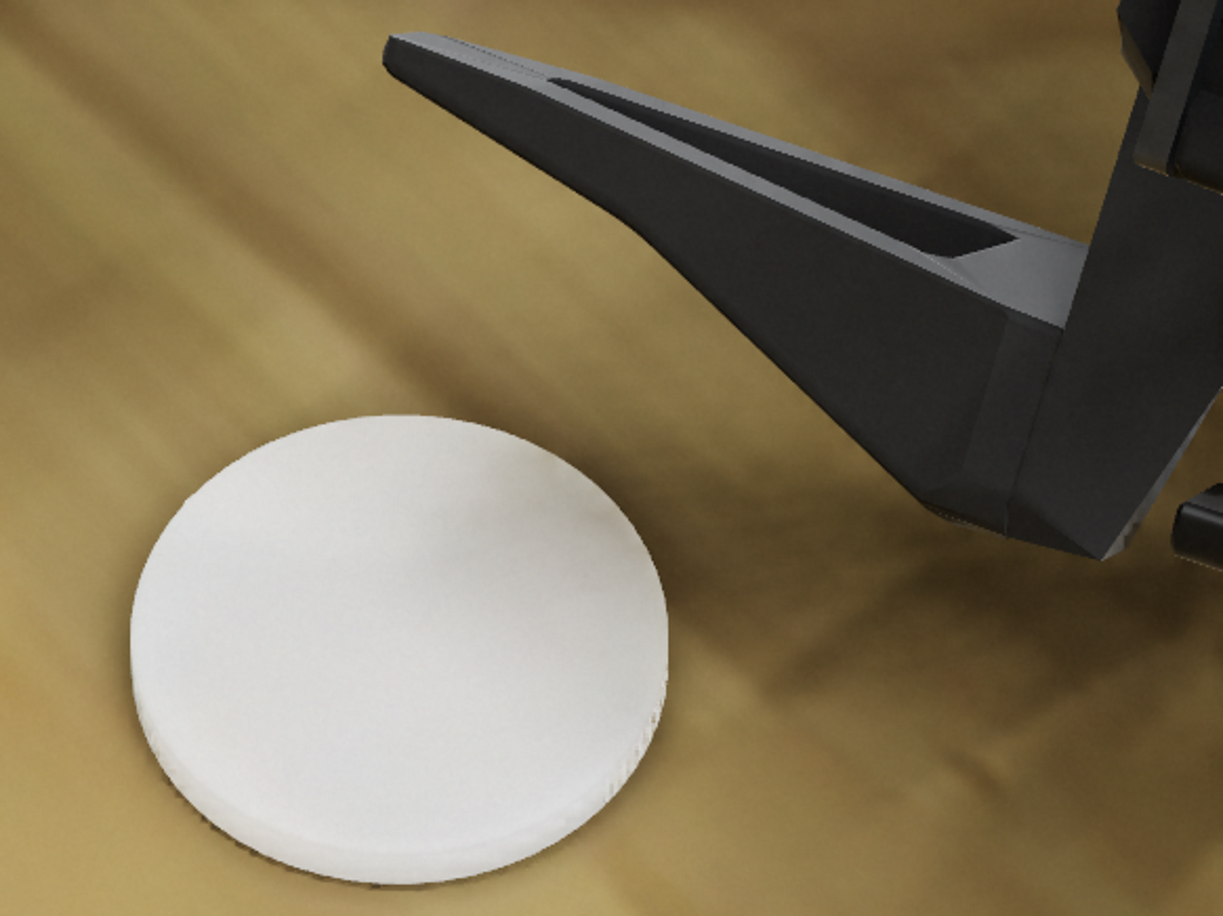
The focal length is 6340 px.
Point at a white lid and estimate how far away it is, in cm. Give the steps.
Location: (494, 698)
Opposite edges: (130, 650), (667, 650)
Size in pixels = 667 - 130 = 537 px
Physical size ≈ 5.4 cm
Distance = focal length × physical size / size in pixels = 6340 × 5.4 / 537 = 63.8 cm
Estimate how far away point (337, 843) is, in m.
0.628
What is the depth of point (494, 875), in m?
0.633
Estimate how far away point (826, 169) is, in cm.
60.6
